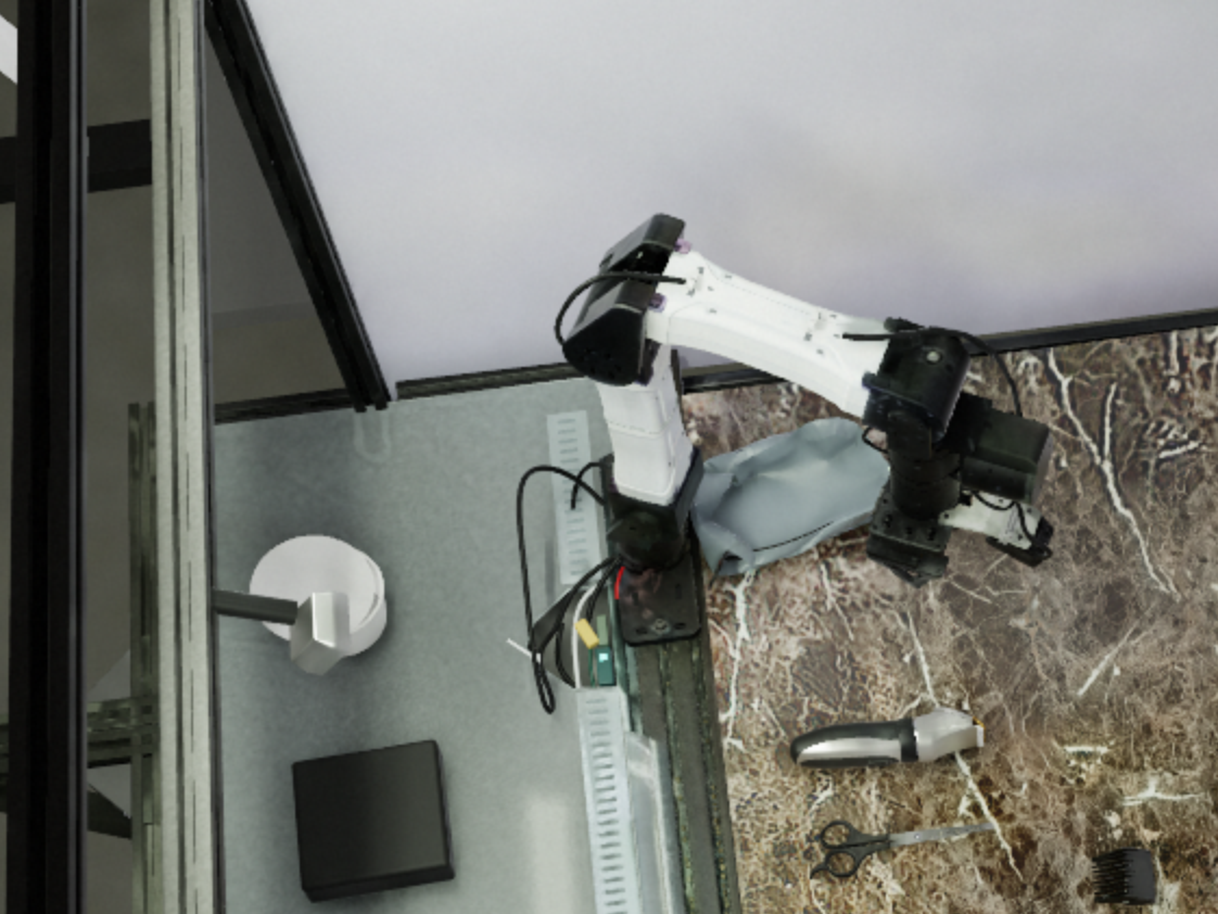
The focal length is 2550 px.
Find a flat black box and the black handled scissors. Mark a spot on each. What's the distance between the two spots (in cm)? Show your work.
Flat black box: pixel (344, 854), depth ≈ 220.3 cm
Black handled scissors: pixel (856, 841), depth ≈ 222.3 cm
Offset across the image ≈ 44.4 cm
Depth offset = 222.3 - 220.3 = 2.0 cm
Straight-line distance = √(offset across the image² + depth offset²) = √(44.4² + 2.0²) = 44.4 cm
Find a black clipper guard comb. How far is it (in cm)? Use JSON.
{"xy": [1132, 878], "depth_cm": 218.9}
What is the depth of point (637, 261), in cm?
193.8
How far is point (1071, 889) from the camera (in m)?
2.202
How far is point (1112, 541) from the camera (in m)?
2.341
